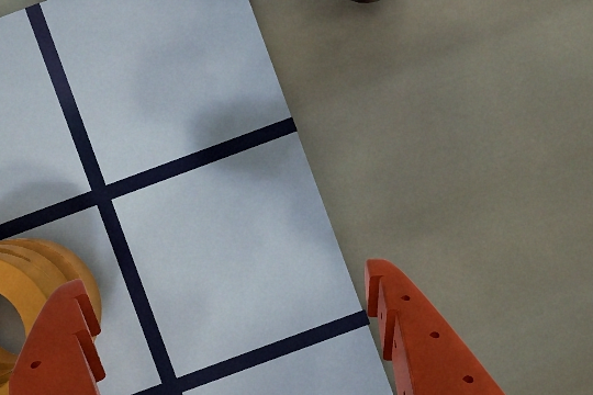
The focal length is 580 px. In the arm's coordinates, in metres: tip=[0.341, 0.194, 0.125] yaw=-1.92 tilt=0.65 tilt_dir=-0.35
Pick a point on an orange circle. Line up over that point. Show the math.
Orange circle: at (37, 259)
Spot straight below the gripper: (299, 251)
Gap right in the image ≈ -0.070 m
Gap up in the image ≈ -0.001 m
Image right, in the arm's axes = (cos(yaw), sin(yaw)) = (cos(-1.92), sin(-1.92)) = (-0.342, -0.940)
Image up, in the arm's axes = (-sin(yaw), cos(yaw)) = (0.940, -0.342)
Move = gap right × image right + gap up × image up = -0.070 × (-0.342, -0.940) + (-0.001) × (0.940, -0.342) = (0.023, 0.066) m
Goal = tip + move = (0.341, 0.194) + (0.023, 0.066) = (0.364, 0.260) m
Length of the move = √(0.023² + 0.066²) = 0.070 m
Lined up to begin with (within 0.02 m)? 0.070 ≥ 0.02, so no
